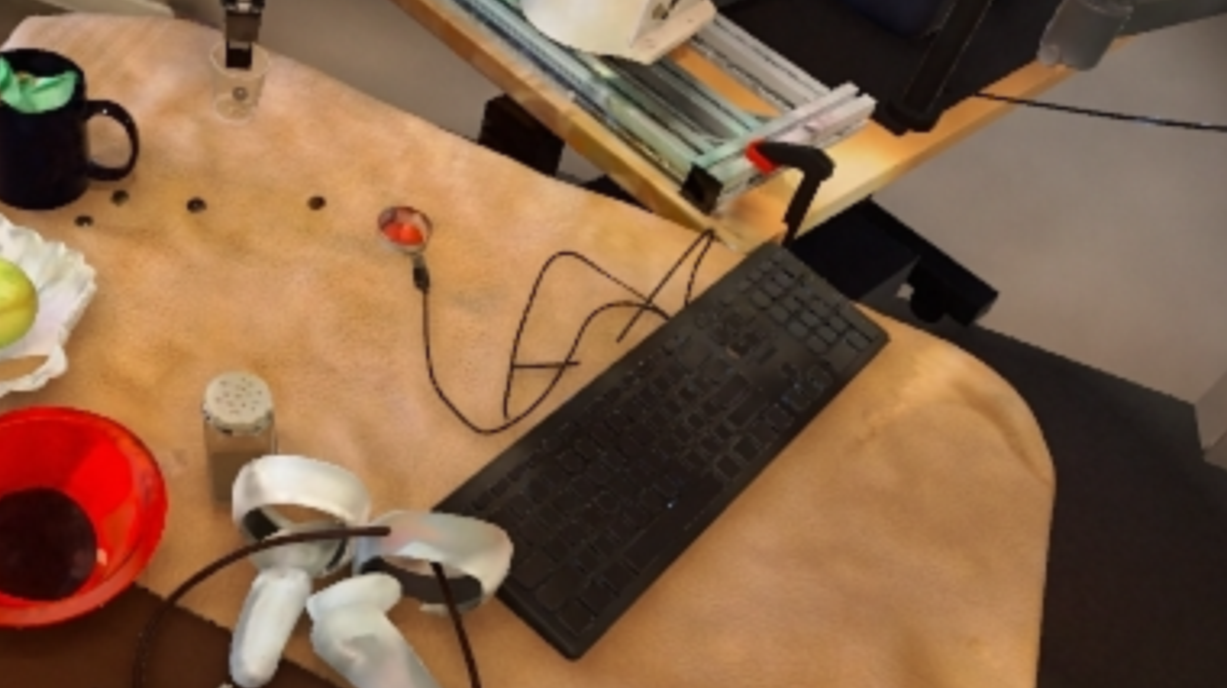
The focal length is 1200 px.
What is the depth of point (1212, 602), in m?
1.94
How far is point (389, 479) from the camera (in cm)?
81.8
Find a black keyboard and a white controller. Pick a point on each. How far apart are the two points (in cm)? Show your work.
Black keyboard: at (637, 469), depth ≈ 84.2 cm
White controller: at (366, 654), depth ≈ 68.5 cm
Offset across the image ≈ 19.5 cm
Depth offset = 84.2 − 68.5 = 15.7 cm
Distance = √(offset across the image² + depth offset²) = √(19.5² + 15.7²) = 25.0 cm
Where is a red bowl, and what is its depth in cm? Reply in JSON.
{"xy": [27, 550], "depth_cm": 72.9}
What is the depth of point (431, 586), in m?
0.76
